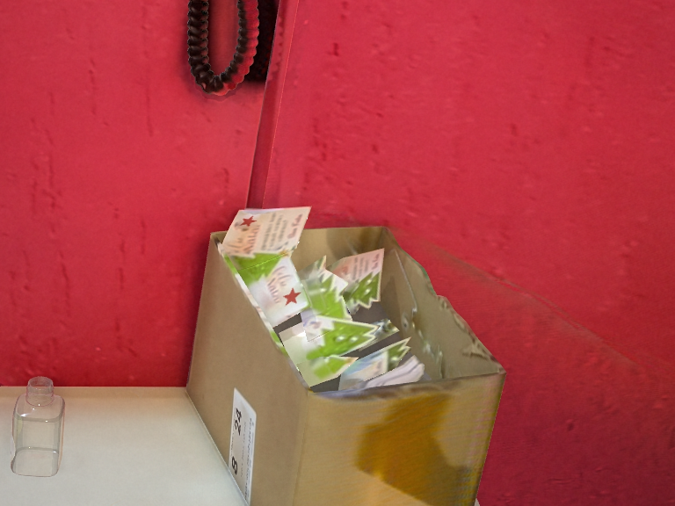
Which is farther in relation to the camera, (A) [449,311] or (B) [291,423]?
(A) [449,311]

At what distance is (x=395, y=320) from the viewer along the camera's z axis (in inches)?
32.05

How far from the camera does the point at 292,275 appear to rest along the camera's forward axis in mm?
758

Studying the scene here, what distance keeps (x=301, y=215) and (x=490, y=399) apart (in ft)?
0.604

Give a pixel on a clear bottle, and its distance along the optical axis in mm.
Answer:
[32, 439], 714 mm

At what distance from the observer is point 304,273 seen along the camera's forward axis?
787mm

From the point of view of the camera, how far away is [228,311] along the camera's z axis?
0.754 m

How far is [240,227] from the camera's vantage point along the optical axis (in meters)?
0.789

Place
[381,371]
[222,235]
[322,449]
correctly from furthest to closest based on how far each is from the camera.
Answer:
[222,235] → [381,371] → [322,449]

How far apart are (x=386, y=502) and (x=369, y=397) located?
0.261ft

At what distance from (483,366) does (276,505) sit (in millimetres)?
143

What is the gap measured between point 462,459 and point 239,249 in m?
0.196

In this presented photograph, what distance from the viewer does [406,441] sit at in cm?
67.6

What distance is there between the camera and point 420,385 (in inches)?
25.97

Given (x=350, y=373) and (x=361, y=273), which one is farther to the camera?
(x=361, y=273)

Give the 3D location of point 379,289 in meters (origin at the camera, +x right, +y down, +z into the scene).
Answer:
(0.026, 0.023, 0.758)

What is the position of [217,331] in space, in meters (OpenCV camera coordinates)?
(-0.076, 0.050, 0.774)

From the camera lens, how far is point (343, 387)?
28.08 inches
